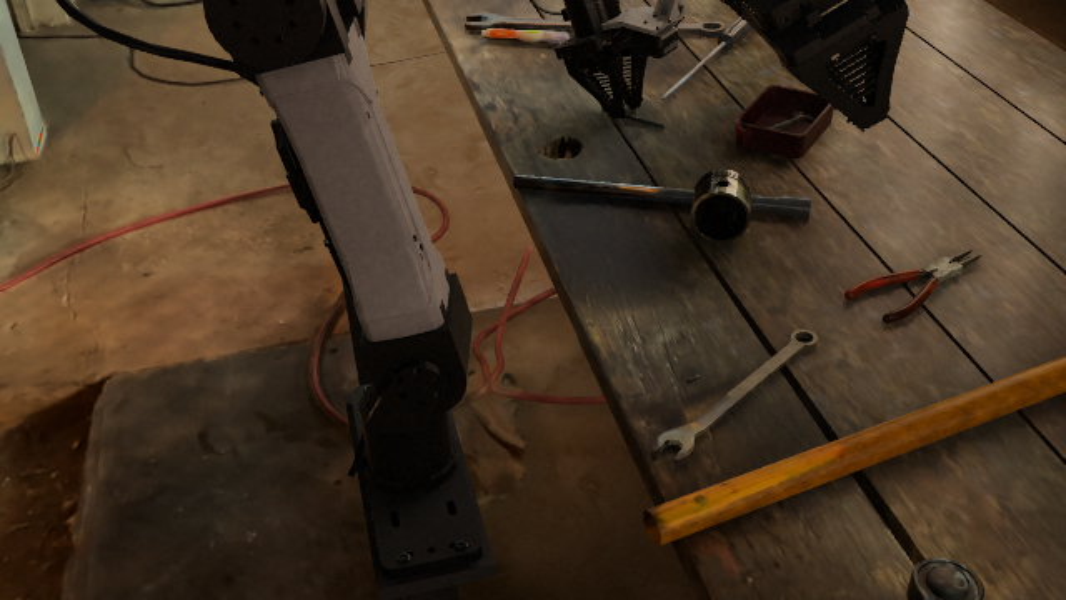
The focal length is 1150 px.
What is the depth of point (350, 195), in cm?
69.3
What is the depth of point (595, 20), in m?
1.259
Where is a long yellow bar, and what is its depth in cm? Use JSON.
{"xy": [868, 447], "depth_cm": 82.5}
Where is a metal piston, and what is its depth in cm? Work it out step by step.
Location: (713, 209)
Edges: (721, 170), (721, 242)
Size in pixels = 242 − 170 = 72 px
Real size ≈ 6.9 cm
Depth = focal length × real size ÷ size in pixels = 1150 × 6.9 ÷ 72 = 110.2 cm
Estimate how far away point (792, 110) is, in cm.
131.2
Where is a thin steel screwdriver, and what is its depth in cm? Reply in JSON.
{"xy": [733, 35], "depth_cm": 146.2}
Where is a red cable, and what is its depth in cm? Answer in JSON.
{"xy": [497, 374], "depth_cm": 223.2}
